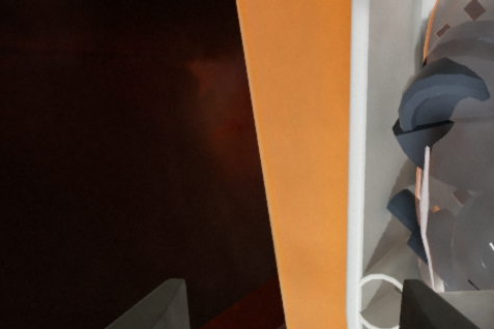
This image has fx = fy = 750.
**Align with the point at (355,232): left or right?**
Aligning the TCP with the point at (355,232) requires a shift to the right.

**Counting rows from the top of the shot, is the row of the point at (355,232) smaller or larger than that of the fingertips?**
The row number is smaller for the point at (355,232).

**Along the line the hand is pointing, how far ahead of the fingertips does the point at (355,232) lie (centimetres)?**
In the gripper's forward direction, the gap from the tips to the point at (355,232) measures 10.4 centimetres.

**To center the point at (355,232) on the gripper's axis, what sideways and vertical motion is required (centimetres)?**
The alignment correction needed for the point at (355,232) in the gripper's own frame is 1.9 centimetres right and 5.1 centimetres down.

